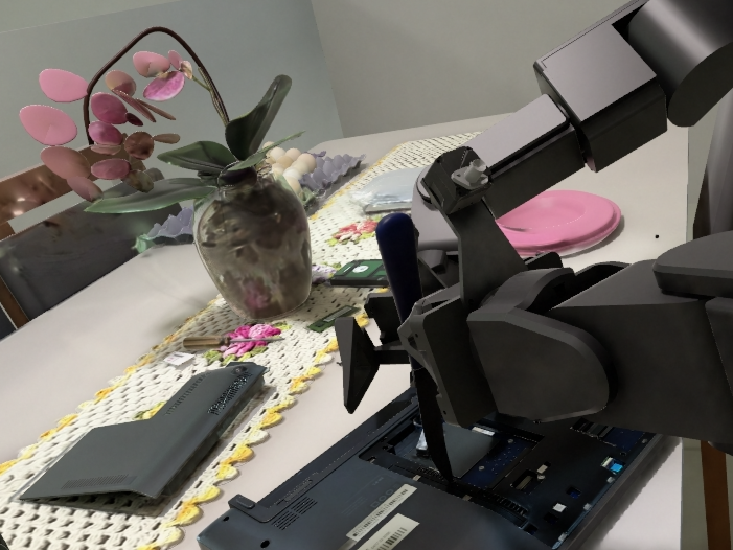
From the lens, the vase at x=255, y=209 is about 0.94 metres away.
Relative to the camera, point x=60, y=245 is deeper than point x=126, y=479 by 0.70 metres.
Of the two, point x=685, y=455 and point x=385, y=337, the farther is point x=685, y=455.
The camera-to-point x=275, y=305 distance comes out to 0.99 metres.
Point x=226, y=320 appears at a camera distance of 1.03 metres.
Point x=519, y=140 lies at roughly 0.69 metres from the camera.
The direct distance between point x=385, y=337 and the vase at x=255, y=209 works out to 0.33 metres.
